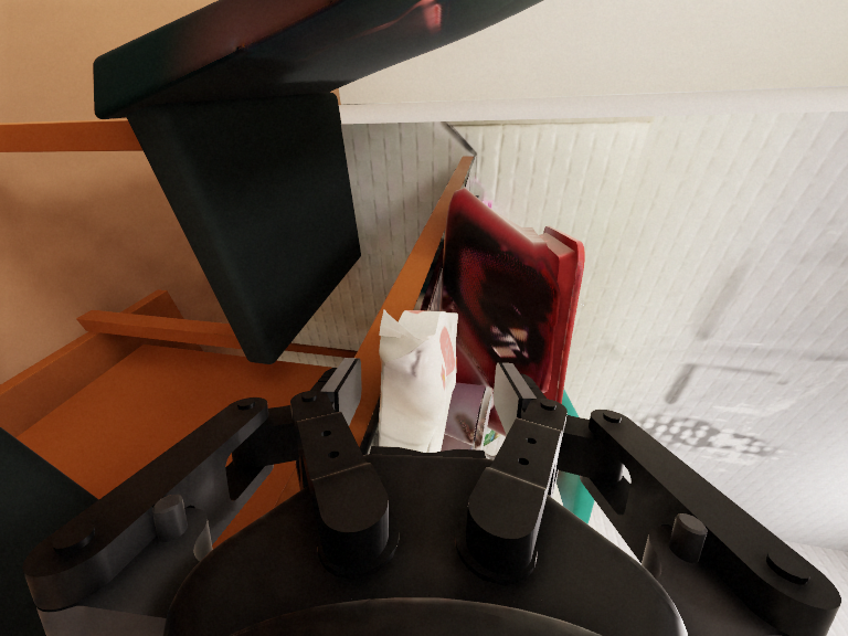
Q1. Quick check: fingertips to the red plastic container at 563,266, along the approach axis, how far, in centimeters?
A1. Approximately 14.3 cm.

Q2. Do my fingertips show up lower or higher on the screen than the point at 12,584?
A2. Higher.

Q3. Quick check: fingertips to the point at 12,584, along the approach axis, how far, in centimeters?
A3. Approximately 6.1 cm.

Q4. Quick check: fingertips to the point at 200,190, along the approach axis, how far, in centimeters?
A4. Approximately 29.6 cm.

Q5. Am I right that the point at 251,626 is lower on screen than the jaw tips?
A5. Yes.

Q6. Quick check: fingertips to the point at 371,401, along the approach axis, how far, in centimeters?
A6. Approximately 1.7 cm.

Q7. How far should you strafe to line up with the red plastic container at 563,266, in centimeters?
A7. 11.8 cm to the right.

